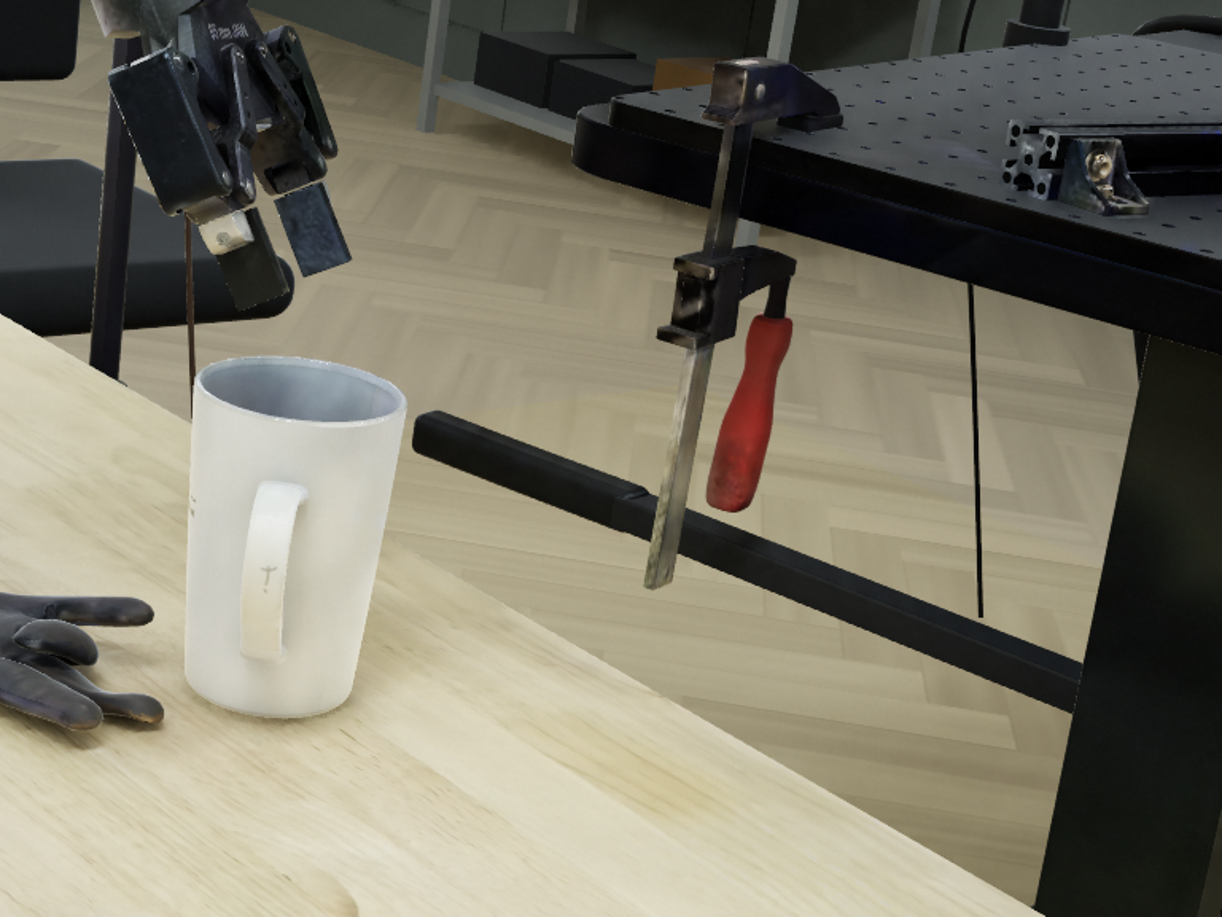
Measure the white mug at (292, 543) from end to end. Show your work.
Real size ≈ 14.6 cm
Edge pixels: (285, 717), (301, 358)
Apparent size = sqrt((301 - 285)^2 + (717 - 358)^2) = 359 px
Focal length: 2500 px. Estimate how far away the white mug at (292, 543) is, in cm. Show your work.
Distance from the camera = focal length * real size / apparent size = 2500 * 14.6 / 359 = 101.7 cm
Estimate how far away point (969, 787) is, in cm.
262.2
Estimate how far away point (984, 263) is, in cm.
108.9
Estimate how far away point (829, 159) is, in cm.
112.9
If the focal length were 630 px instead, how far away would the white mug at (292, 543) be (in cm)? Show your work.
Distance from the camera = focal length * real size / apparent size = 630 * 14.6 / 359 = 25.6 cm
